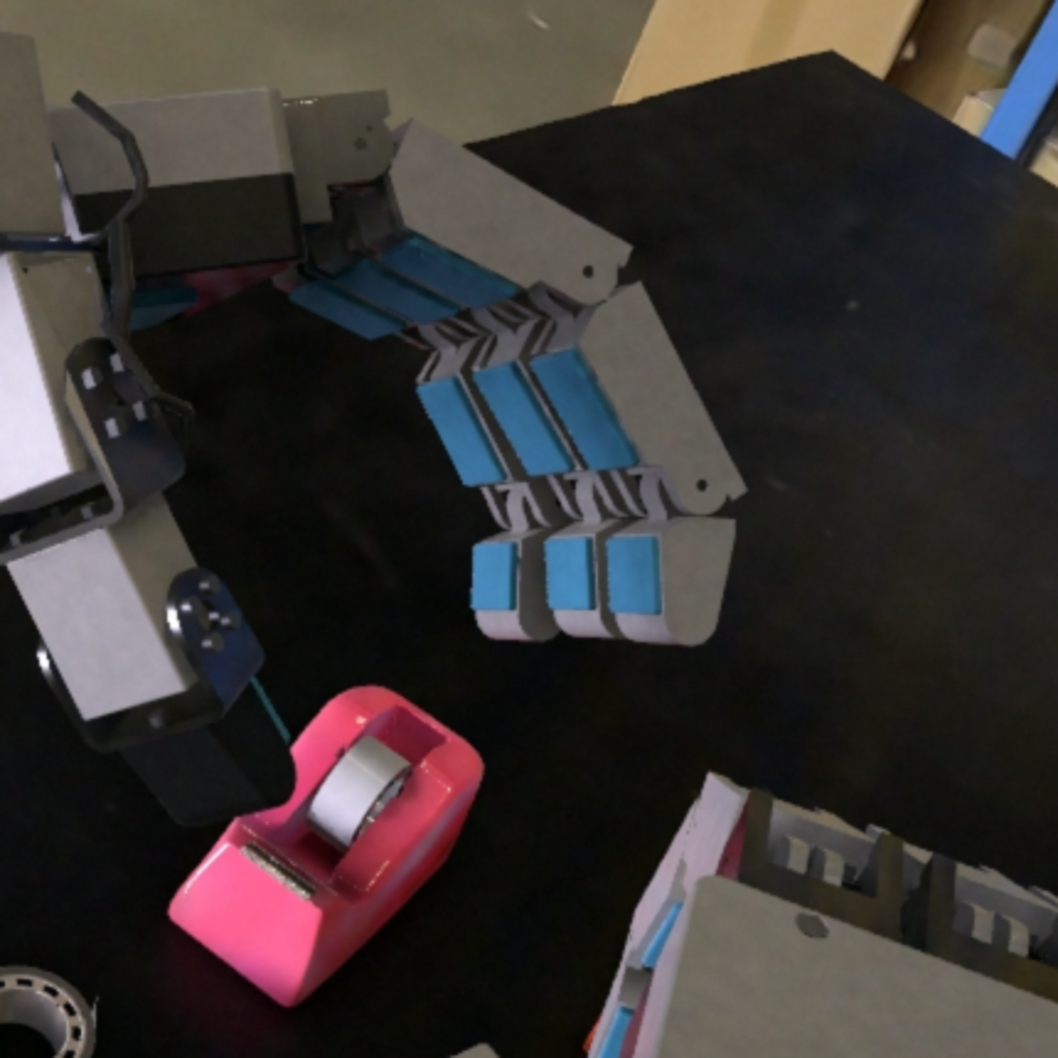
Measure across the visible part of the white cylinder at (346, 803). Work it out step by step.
Physical size ~ 3.5 cm
Edges: (320, 836), (390, 748)
Size in the image = sqrt((390 - 320)**2 + (836 - 748)**2) = 112 px
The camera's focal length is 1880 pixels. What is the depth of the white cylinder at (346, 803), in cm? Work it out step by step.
Distance from the camera = focal length * physical size / size in the image = 1880 * 3.5 / 112 = 58.8 cm
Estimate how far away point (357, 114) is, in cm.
41.4
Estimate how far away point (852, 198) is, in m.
1.09
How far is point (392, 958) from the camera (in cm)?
58.5
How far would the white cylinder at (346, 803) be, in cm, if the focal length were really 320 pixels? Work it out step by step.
Distance from the camera = focal length * physical size / size in the image = 320 * 3.5 / 112 = 10.0 cm
